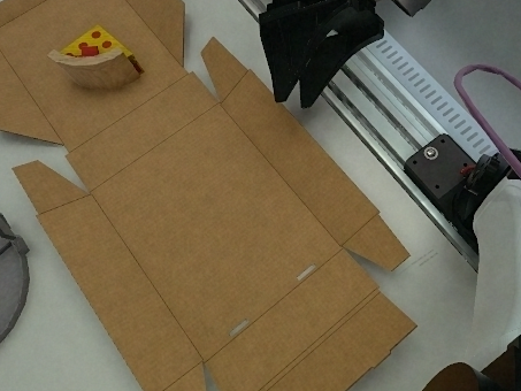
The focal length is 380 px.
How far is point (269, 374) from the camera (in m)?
0.38
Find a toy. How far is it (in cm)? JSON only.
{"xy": [87, 39], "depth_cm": 48.0}
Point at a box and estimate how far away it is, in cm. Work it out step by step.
Pixel: (192, 198)
Endpoints: (73, 277), (292, 114)
Size in the image = √((292 - 73)² + (277 - 114)²) = 273 px
True size ≈ 30.4 cm
Distance from the camera = focal length · true size / size in the image = 380 · 30.4 / 273 = 42.3 cm
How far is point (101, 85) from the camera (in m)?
0.49
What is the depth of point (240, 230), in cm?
44.2
